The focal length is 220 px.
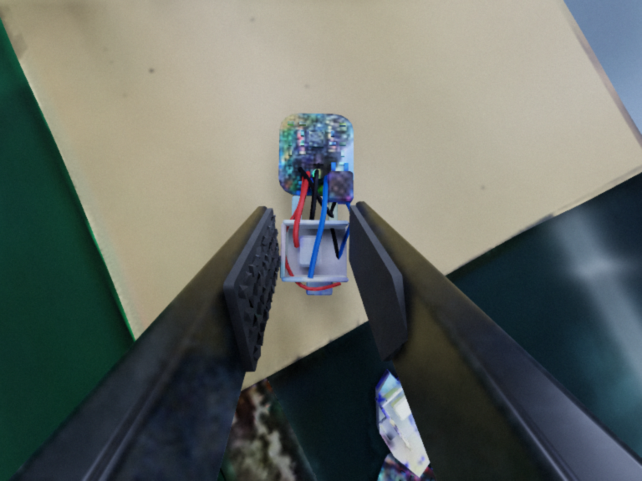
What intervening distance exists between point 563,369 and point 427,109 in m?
0.21

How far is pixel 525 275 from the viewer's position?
16.5 centimetres

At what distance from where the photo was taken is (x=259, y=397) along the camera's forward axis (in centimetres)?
15.1

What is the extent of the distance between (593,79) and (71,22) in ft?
1.26

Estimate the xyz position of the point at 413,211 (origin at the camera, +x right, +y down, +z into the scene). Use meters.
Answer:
(0.065, -0.020, 0.158)

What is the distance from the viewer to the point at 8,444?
0.488ft

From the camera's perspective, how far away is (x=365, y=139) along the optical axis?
0.16 meters

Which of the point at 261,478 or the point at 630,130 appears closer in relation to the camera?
the point at 261,478

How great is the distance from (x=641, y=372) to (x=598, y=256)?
0.288 feet

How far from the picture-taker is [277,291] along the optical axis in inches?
5.84

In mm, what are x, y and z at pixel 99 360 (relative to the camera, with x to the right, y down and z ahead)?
(-153, 83, 155)

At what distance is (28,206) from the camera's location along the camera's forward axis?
160 millimetres

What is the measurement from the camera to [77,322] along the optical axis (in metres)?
0.16

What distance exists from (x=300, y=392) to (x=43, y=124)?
0.27 meters

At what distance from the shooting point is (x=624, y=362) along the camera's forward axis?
16.3 cm
